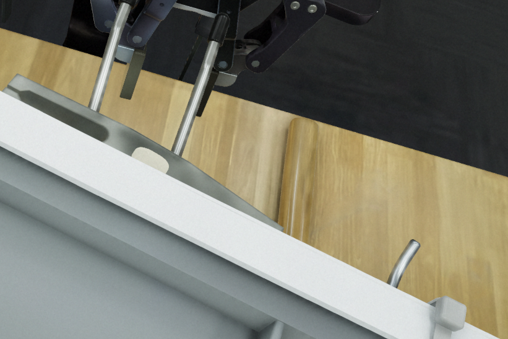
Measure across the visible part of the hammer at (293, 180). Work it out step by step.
True size ≈ 2.9 cm
Opposite edges: (282, 179), (314, 182)
Size in the image = √((314 - 282)² + (182 - 179)²) = 32 px
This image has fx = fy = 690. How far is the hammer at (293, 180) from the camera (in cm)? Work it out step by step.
Depth = focal length · true size / size in the image = 690 · 2.9 / 32 = 62.5 cm
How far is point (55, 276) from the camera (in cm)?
15.8
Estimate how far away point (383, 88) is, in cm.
173.9
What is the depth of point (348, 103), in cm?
168.3
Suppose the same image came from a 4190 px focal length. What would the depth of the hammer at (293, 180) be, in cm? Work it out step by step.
Depth = focal length · true size / size in the image = 4190 · 2.9 / 32 = 379.7 cm
